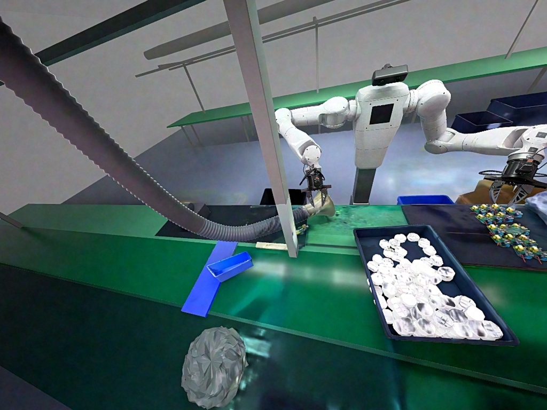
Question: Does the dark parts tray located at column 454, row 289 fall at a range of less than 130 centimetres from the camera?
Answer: Yes

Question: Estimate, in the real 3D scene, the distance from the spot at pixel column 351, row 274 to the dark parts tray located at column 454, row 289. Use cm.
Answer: About 37.4 centimetres

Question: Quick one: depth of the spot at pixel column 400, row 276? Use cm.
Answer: About 69.1 centimetres

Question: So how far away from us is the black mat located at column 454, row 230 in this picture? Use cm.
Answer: About 84.5 centimetres

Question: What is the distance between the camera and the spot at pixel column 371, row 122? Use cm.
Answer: About 83.5 centimetres

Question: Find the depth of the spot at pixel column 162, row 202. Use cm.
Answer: About 63.7 centimetres

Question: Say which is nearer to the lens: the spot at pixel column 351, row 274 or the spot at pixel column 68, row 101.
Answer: The spot at pixel column 68, row 101

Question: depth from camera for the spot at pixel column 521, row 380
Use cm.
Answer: About 48.8 centimetres

